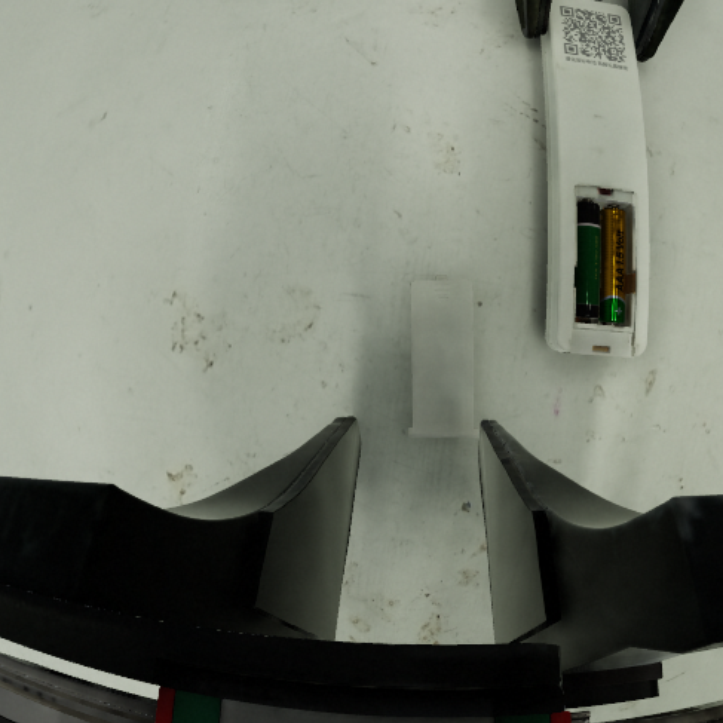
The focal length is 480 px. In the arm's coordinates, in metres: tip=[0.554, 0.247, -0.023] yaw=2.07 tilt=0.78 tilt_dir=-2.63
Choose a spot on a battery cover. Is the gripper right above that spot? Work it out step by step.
Battery cover: at (453, 398)
Where the gripper would land: (421, 396)
Error right in the picture ≈ 0.012 m
Error up in the picture ≈ -0.001 m
Picture right, in the arm's axes = (cos(yaw), sin(yaw)) = (cos(2.07), sin(2.07)) = (-0.479, 0.878)
Picture up, in the arm's axes = (-sin(yaw), cos(yaw)) = (-0.878, -0.479)
Move = error right * picture right + error up * picture up = 0.012 * (-0.479, 0.878) + (-0.001) * (-0.878, -0.479) = (-0.005, 0.011) m
Goal = tip + move = (0.554, 0.247) + (-0.005, 0.011) = (0.549, 0.258) m
Length of the move = sqrt((-0.005)^2 + 0.011^2) = 0.012 m
Lined up (within 0.02 m)? 0.012 < 0.02, so yes
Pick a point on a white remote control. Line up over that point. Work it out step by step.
White remote control: at (610, 177)
Where the gripper would land: (421, 396)
Error right in the picture ≈ 0.069 m
Error up in the picture ≈ 0.083 m
Picture right, in the arm's axes = (cos(yaw), sin(yaw)) = (cos(2.07), sin(2.07)) = (-0.479, 0.878)
Picture up, in the arm's axes = (-sin(yaw), cos(yaw)) = (-0.878, -0.479)
Move = error right * picture right + error up * picture up = 0.069 * (-0.479, 0.878) + 0.083 * (-0.878, -0.479) = (-0.106, 0.021) m
Goal = tip + move = (0.554, 0.247) + (-0.106, 0.021) = (0.448, 0.268) m
Length of the move = sqrt((-0.106)^2 + 0.021^2) = 0.108 m
Already lined up (within 0.02 m)? 0.108 >= 0.02, so no
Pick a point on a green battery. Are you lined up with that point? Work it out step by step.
Green battery: at (582, 273)
Where the gripper would land: (421, 396)
Error right in the picture ≈ 0.058 m
Error up in the picture ≈ 0.047 m
Picture right, in the arm's axes = (cos(yaw), sin(yaw)) = (cos(2.07), sin(2.07)) = (-0.479, 0.878)
Picture up, in the arm's axes = (-sin(yaw), cos(yaw)) = (-0.878, -0.479)
Move = error right * picture right + error up * picture up = 0.058 * (-0.479, 0.878) + 0.047 * (-0.878, -0.479) = (-0.069, 0.028) m
Goal = tip + move = (0.554, 0.247) + (-0.069, 0.028) = (0.485, 0.275) m
Length of the move = sqrt((-0.069)^2 + 0.028^2) = 0.074 m
Lined up (within 0.02 m)? 0.074 >= 0.02, so no
